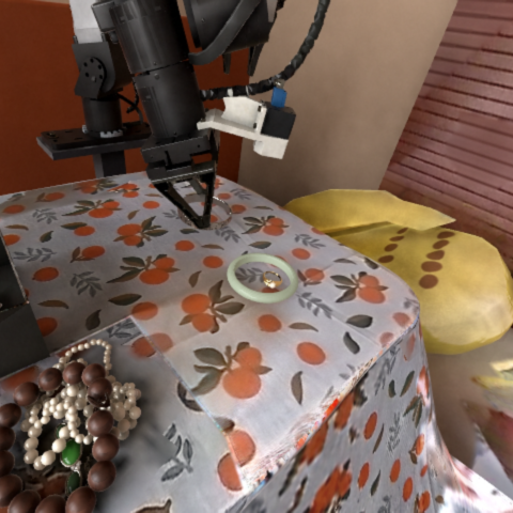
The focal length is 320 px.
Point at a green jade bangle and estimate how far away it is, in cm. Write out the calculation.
Position in the image: (260, 296)
Opposite edges: (227, 278), (297, 278)
Size in the image = 297 - 227 = 70 px
Actual size ≈ 7.2 cm
Depth = focal length × actual size / size in the image = 320 × 7.2 / 70 = 32.9 cm
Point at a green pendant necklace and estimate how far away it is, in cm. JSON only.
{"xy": [71, 452], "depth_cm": 18.8}
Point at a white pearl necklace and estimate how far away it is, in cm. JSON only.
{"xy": [73, 419], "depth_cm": 19.5}
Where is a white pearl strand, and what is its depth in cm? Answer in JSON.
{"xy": [65, 434], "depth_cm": 19.2}
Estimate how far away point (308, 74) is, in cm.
160.2
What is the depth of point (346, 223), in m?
0.58
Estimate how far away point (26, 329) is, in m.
0.22
